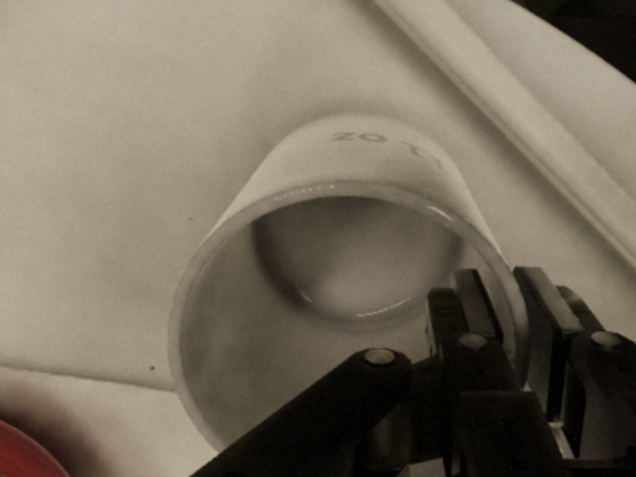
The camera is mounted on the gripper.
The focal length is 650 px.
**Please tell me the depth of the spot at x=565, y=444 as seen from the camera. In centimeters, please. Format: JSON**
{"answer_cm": 12.8}

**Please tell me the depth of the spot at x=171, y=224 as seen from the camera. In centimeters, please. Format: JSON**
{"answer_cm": 24.1}

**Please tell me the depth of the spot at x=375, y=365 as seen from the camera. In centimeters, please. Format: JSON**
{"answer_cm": 11.8}

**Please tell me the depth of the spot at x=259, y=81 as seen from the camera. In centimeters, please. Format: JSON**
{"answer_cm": 22.2}

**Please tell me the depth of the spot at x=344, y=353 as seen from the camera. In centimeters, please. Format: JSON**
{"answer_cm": 22.1}

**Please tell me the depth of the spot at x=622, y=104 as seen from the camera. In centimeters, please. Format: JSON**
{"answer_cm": 22.3}

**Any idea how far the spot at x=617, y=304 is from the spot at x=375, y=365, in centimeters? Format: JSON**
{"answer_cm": 16.1}

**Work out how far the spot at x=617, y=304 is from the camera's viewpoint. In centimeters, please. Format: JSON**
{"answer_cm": 24.2}

